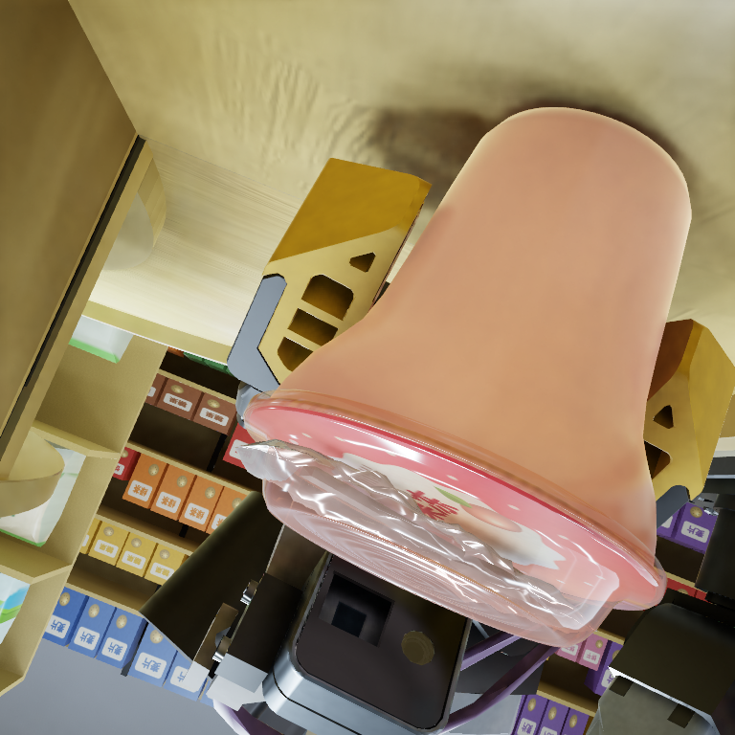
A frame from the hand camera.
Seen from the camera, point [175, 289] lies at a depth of 66.9 centimeters.
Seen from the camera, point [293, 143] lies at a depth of 27.0 centimeters.
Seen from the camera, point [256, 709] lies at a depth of 29.8 centimeters.
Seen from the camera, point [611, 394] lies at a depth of 16.0 centimeters.
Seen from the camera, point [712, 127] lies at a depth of 17.3 centimeters.
